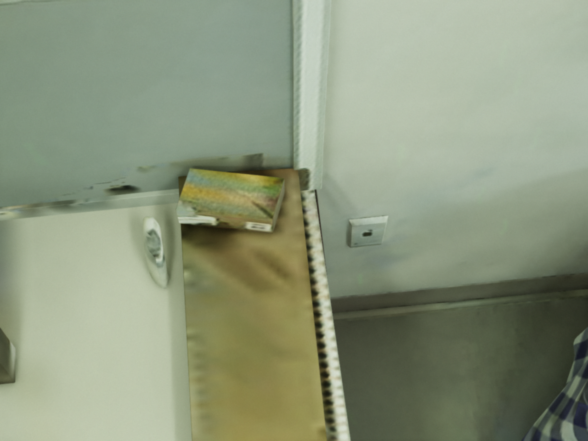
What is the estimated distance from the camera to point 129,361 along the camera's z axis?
1629 millimetres

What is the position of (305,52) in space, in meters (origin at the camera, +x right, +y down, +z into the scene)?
(0.015, -0.223, 1.390)

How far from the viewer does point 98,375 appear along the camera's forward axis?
162.0 centimetres

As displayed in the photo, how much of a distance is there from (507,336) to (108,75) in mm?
1351

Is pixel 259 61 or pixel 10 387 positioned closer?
pixel 259 61

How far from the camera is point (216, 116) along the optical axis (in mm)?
1530

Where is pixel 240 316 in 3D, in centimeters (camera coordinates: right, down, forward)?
(-8.1, 14.4, 158.0)

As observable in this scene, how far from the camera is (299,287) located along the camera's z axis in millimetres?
1600

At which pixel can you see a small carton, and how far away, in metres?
(221, 190), 1.615 metres

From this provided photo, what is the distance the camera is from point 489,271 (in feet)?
7.572

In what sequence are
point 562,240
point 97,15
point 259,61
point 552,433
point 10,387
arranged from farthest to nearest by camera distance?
point 562,240 → point 552,433 → point 10,387 → point 259,61 → point 97,15

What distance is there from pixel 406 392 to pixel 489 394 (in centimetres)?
18.8

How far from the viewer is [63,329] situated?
5.417 ft

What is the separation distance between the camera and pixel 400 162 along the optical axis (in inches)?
70.81

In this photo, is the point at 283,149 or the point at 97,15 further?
the point at 283,149

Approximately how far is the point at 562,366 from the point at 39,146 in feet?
4.528

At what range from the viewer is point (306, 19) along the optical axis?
4.347 ft

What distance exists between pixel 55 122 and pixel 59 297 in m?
0.321
